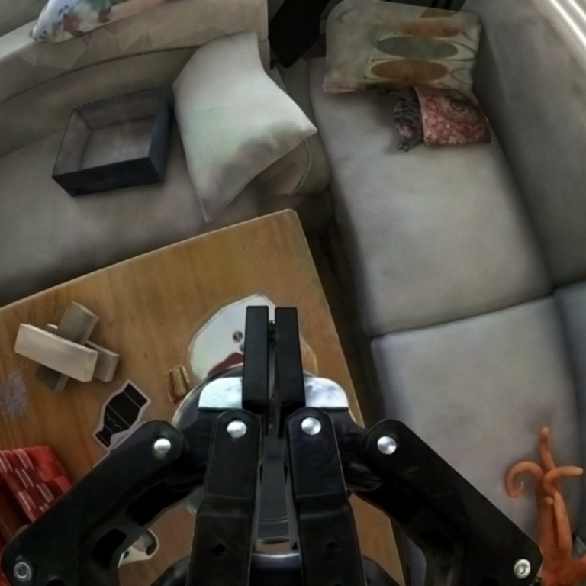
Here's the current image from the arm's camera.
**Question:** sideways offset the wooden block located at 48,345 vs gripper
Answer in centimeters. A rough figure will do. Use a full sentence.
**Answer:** To line the gripper up with the wooden block located at 48,345, it needs to move 17 cm left.

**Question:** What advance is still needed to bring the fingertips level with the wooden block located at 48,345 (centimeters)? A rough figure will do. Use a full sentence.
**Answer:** The gripper's remaining advance to be level with the wooden block located at 48,345 is 7 cm.

